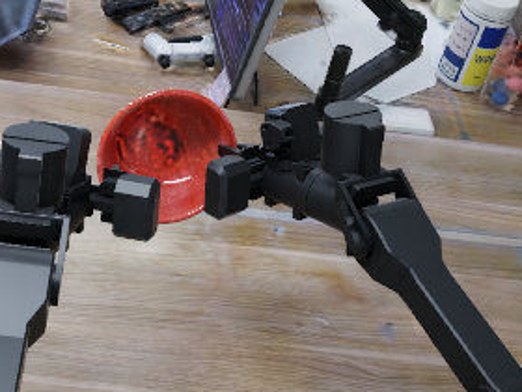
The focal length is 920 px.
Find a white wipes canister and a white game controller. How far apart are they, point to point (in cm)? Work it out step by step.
White wipes canister: pixel (461, 51), depth ≈ 195.2 cm
White game controller: pixel (202, 53), depth ≈ 189.9 cm
Difference in the image plane ≈ 54.9 cm
Depth difference = 195.2 - 189.9 = 5.3 cm
Total distance = √(difference in the image plane² + depth difference²) = √(54.9² + 5.3²) = 55.2 cm
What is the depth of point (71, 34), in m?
1.939
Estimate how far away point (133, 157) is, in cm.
108.7
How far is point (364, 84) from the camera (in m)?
1.790
